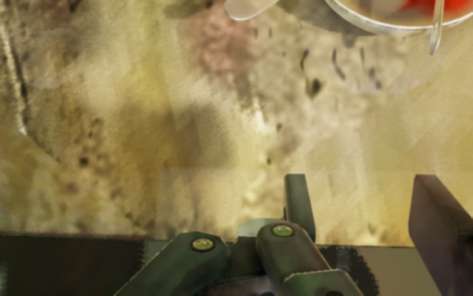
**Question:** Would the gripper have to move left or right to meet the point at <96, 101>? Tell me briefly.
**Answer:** Left, that's it.

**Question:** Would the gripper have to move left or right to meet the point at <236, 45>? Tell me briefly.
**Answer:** Left, that's it.

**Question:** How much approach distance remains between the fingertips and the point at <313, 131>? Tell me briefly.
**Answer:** Looks like 16.1 cm.

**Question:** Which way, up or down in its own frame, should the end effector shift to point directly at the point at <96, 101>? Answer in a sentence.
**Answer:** You'd move down.

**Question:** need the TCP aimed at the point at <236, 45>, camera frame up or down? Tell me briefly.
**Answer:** Up, in the image.

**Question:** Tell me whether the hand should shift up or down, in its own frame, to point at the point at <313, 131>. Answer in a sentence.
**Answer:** The gripper should go down.

